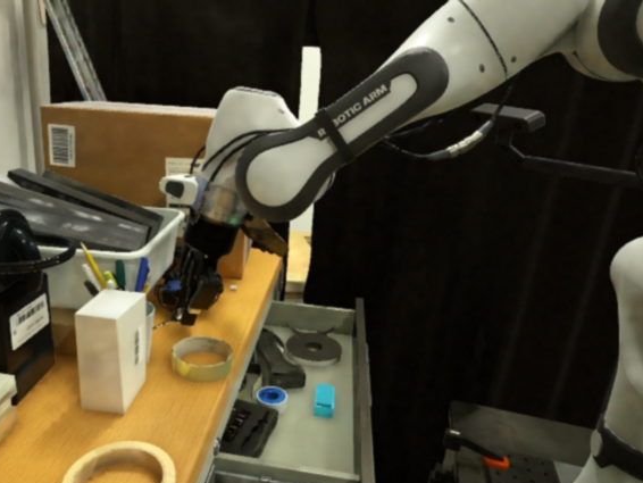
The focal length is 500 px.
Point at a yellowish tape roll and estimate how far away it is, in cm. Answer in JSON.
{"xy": [227, 351], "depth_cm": 70.0}
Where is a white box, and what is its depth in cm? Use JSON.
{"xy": [114, 358], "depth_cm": 55.8}
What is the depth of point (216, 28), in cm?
126.8
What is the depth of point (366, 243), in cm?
137.1
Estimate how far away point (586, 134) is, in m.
1.218
